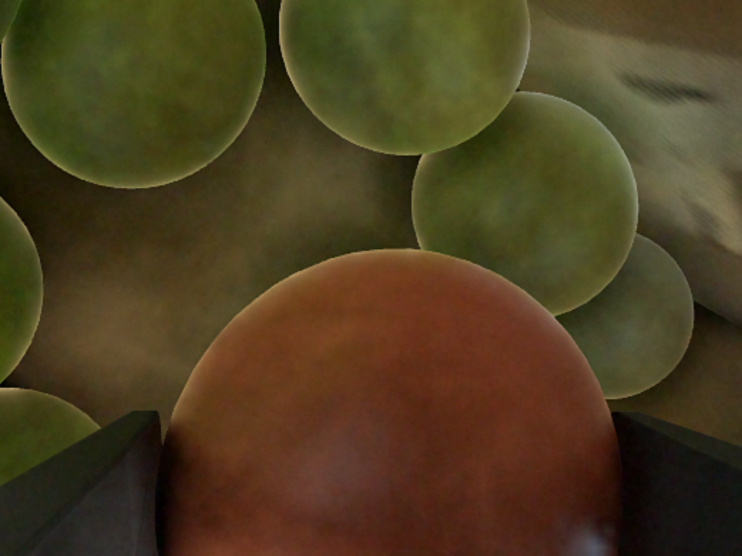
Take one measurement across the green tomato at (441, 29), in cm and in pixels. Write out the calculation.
Physical size ≈ 3.3 cm
Edge pixels: (279, 29), (529, 29)
Size in pixels = 529 - 279 = 250 px
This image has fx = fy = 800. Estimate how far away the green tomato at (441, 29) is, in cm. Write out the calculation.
Depth = focal length * physical size / size in pixels = 800 * 3.3 / 250 = 10.6 cm
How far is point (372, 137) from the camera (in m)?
0.11
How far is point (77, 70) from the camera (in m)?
0.09
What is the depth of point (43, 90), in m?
0.09
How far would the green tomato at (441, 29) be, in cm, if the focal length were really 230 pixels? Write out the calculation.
Depth = focal length * physical size / size in pixels = 230 * 3.3 / 250 = 3.0 cm
